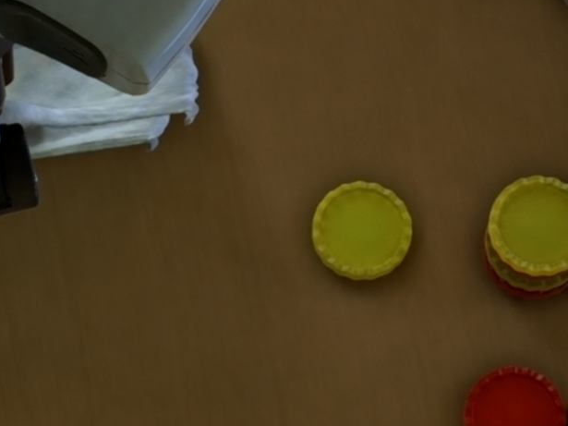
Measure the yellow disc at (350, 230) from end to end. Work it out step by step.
Actual span: about 3.2 cm
Edges: (312, 230), (411, 230)
Apparent span = 411 - 312 = 99 px
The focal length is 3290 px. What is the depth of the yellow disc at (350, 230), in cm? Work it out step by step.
Distance from the camera = focal length * actual span / apparent span = 3290 * 3.2 / 99 = 106.3 cm
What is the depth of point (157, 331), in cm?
106.3
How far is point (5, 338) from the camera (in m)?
1.06
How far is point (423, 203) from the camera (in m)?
1.08
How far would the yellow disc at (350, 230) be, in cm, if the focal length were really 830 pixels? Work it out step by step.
Distance from the camera = focal length * actual span / apparent span = 830 * 3.2 / 99 = 26.8 cm
